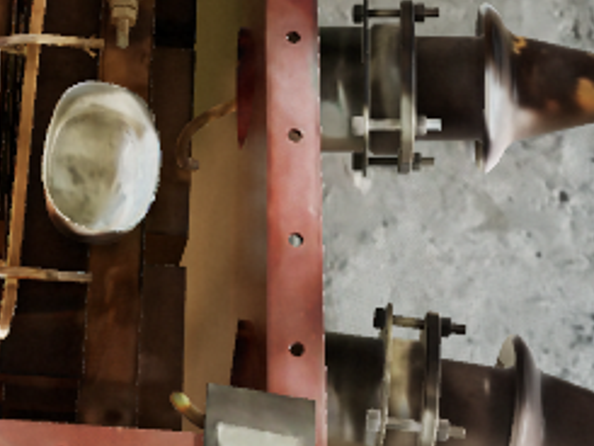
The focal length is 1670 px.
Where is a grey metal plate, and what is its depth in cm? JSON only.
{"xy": [246, 418], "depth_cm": 109.2}
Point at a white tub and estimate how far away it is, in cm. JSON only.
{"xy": [115, 185], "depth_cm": 125.0}
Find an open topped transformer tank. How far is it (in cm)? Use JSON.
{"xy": [54, 369], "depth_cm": 118.5}
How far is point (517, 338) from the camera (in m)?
1.164
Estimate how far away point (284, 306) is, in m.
1.133
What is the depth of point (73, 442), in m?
1.071
